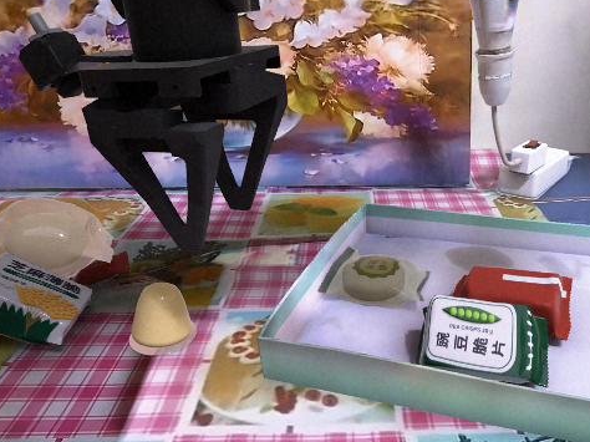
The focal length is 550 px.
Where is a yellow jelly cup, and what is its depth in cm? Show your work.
Position in the image: (163, 331)
Opposite edges: (163, 282), (163, 354)
Size in the image = 354 - 282 = 72 px
Physical size ≈ 4.8 cm
Depth = focal length · physical size / size in the image = 550 · 4.8 / 72 = 36.7 cm
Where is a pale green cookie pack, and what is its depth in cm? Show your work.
Position in the image: (349, 279)
Opposite edges: (329, 269), (421, 289)
Size in the image = √((421 - 329)² + (289 - 269)²) = 94 px
Physical size ≈ 7.3 cm
Depth = focal length · physical size / size in the image = 550 · 7.3 / 94 = 42.7 cm
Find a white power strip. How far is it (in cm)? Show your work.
Position in the image: (534, 156)
Opposite edges: (527, 197), (538, 142)
Size in the image = √((538 - 527)² + (197 - 142)²) = 56 px
Physical size ≈ 6.3 cm
Depth = focal length · physical size / size in the image = 550 · 6.3 / 56 = 61.9 cm
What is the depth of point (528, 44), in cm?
74.6
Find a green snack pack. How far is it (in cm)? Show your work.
Position in the image: (493, 351)
Opposite edges: (420, 331), (547, 348)
Size in the image = √((547 - 420)² + (348 - 331)²) = 128 px
Physical size ≈ 7.5 cm
Depth = focal length · physical size / size in the image = 550 · 7.5 / 128 = 32.2 cm
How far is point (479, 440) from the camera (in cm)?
29.1
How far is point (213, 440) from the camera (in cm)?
29.5
